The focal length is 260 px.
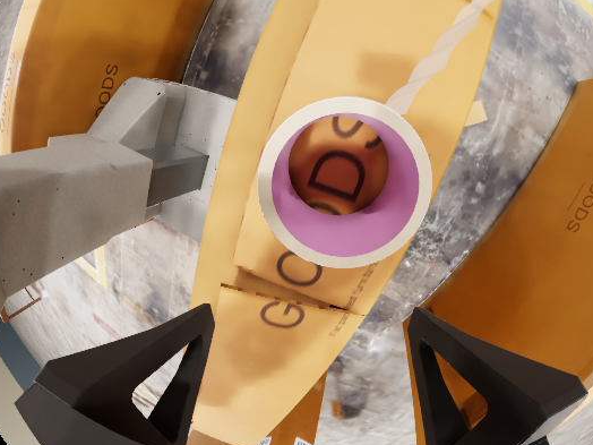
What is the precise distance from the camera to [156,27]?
65.9cm

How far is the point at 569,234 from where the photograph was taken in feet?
1.433

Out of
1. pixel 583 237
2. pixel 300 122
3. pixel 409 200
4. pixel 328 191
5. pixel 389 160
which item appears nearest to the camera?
pixel 300 122

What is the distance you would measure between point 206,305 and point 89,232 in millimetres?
472

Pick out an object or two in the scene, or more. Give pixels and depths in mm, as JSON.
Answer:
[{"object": "tape", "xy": [465, 23], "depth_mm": 111}]

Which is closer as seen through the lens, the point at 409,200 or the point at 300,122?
the point at 300,122

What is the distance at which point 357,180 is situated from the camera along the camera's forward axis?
0.215 metres

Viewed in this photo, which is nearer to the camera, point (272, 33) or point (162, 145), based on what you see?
point (272, 33)

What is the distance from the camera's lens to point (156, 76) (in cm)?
80.3

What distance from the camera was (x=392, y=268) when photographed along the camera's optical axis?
0.795 feet

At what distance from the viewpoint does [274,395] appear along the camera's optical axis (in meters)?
0.344

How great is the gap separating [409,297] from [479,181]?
0.559 m

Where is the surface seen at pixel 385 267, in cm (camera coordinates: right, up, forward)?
(8.6, -4.4, 24.2)

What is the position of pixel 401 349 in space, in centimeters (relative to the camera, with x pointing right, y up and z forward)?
(50.6, -62.9, 111.6)

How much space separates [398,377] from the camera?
3.866ft

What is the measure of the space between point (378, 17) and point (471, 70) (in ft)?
0.307

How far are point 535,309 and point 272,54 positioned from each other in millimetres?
785

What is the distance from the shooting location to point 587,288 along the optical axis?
31.6 cm
